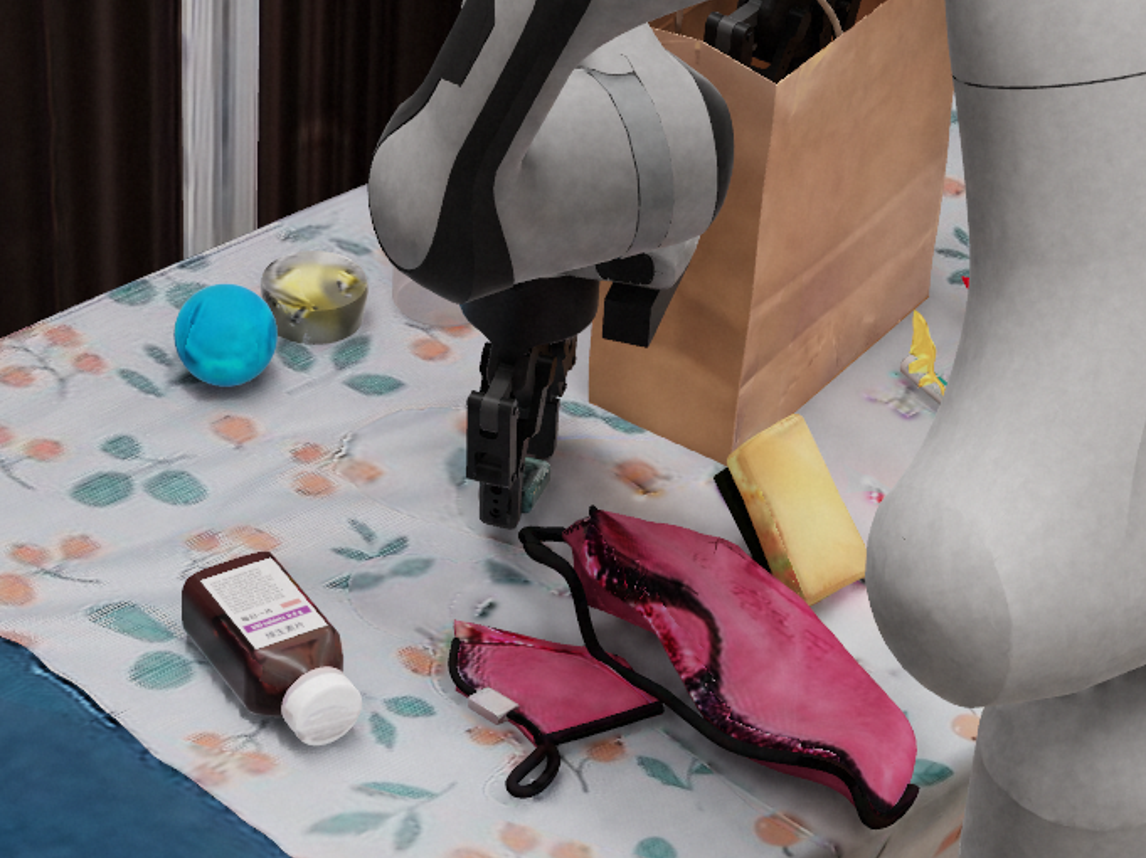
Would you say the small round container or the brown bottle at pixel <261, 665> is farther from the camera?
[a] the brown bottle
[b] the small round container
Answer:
b
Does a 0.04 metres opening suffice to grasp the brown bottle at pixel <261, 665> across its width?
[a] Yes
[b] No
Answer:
b
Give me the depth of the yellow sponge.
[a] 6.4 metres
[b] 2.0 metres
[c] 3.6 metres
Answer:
b
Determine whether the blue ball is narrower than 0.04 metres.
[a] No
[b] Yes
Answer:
a
